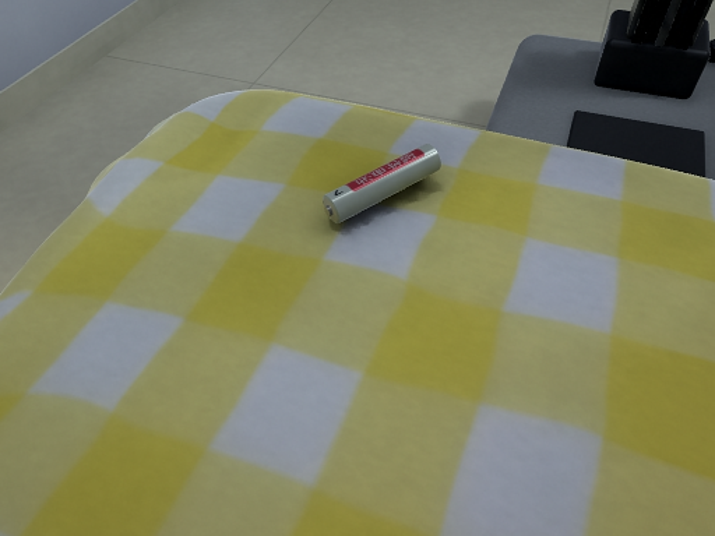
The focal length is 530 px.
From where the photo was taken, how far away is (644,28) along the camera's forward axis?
85.7 cm

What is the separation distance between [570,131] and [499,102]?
0.501 ft

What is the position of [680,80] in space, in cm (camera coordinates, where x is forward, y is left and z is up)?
(89.3, -54.1, 31.4)

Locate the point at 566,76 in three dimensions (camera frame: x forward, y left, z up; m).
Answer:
(0.981, -0.384, 0.353)

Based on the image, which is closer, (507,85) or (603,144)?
(603,144)

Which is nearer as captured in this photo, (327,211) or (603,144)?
(327,211)

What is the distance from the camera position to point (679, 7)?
0.831 m

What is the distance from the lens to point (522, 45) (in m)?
1.081

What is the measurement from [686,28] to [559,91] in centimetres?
20.2

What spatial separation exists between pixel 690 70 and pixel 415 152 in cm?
91.7

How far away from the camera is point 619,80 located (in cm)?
93.0

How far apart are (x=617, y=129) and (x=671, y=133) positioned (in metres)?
0.080

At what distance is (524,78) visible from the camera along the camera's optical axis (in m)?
0.982

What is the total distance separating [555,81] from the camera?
971 millimetres

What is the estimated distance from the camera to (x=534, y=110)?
916 millimetres

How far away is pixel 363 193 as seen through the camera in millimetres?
174

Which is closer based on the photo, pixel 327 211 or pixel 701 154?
pixel 327 211

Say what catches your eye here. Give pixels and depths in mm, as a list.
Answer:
- silver battery (388, 175): 177 mm
